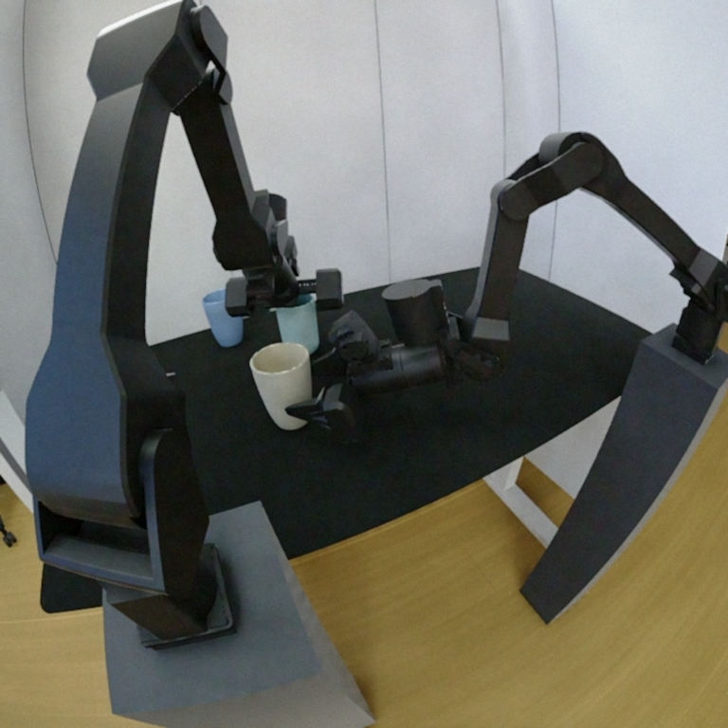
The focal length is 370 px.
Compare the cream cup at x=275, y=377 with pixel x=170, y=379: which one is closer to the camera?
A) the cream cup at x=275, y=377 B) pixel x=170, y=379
B)
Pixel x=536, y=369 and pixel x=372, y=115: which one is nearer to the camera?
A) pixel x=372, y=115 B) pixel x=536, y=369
B)
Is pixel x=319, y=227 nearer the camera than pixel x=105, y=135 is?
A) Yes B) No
B)
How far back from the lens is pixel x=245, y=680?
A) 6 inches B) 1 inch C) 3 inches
A)
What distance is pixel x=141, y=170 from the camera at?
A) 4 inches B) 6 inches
B)
